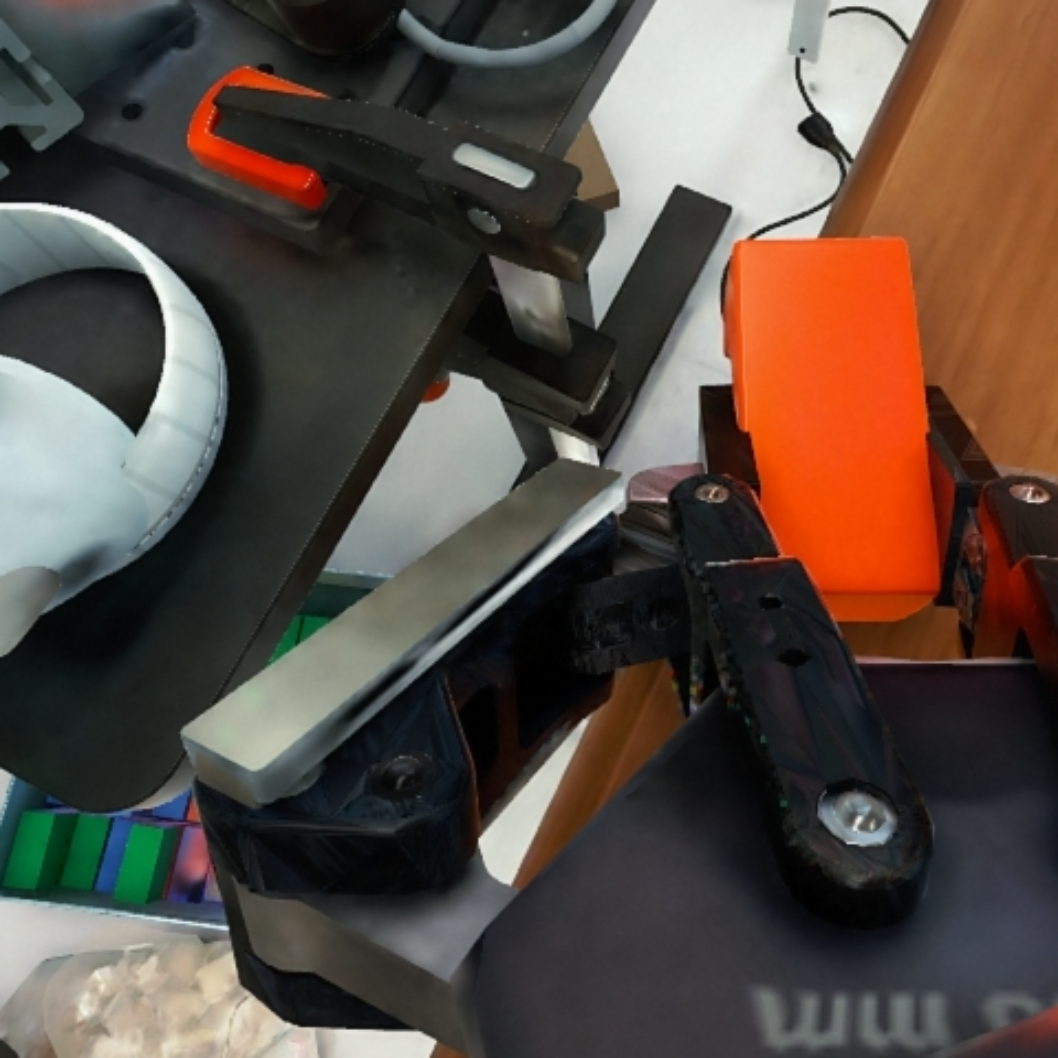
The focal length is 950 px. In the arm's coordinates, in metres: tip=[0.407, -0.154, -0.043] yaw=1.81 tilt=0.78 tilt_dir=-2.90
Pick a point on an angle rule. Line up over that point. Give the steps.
Angle rule: at (358, 1)
Going straight down, the gripper lands at: (800, 458)
Gap right in the picture ~ -0.104 m
Gap up in the picture ~ 0.124 m
Picture right, in the arm's axes = (cos(yaw), sin(yaw)) = (cos(1.81), sin(1.81)) = (-0.237, 0.972)
Picture up, in the arm's axes = (-sin(yaw), cos(yaw)) = (-0.972, -0.237)
Move = gap right * picture right + gap up * picture up = -0.104 * (-0.237, 0.972) + 0.124 * (-0.972, -0.237) = (-0.096, -0.130) m
Target = tip + move = (0.407, -0.154) + (-0.096, -0.130) = (0.311, -0.284) m
Length of the move = sqrt((-0.096)**2 + (-0.130)**2) = 0.162 m
Lined up to begin with (within 0.02 m)? 0.162 >= 0.02, so no
